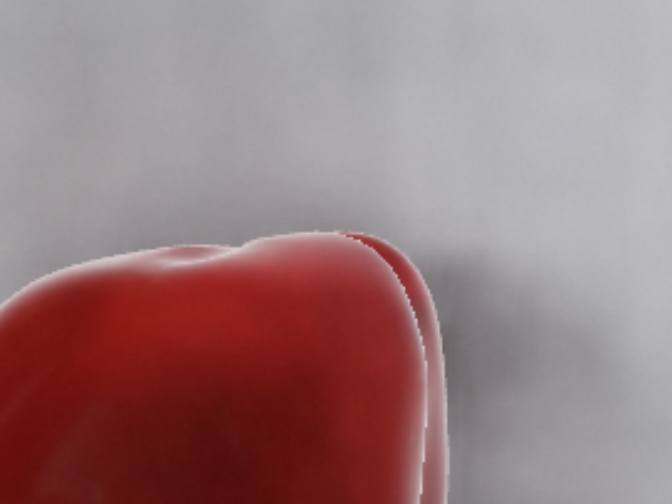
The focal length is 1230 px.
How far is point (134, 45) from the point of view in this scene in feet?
0.496

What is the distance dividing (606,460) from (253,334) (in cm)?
6.5

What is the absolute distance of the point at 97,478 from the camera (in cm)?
10.8

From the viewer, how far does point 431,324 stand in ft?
0.438

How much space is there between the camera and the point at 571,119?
14.9 cm

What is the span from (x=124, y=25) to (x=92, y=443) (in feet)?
0.205

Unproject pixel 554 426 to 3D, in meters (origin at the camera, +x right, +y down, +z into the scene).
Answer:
(0.027, 0.022, 0.154)

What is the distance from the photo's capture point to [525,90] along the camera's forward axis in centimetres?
14.9

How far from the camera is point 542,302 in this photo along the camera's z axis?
0.152 m

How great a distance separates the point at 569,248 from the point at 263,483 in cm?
6.0

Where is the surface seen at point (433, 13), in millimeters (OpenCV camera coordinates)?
(12, -28, 148)

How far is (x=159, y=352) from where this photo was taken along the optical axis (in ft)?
0.349

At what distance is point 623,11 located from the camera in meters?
0.147

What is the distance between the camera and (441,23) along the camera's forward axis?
148mm

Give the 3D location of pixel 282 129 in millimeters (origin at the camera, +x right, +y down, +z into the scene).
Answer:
(-7, -15, 151)
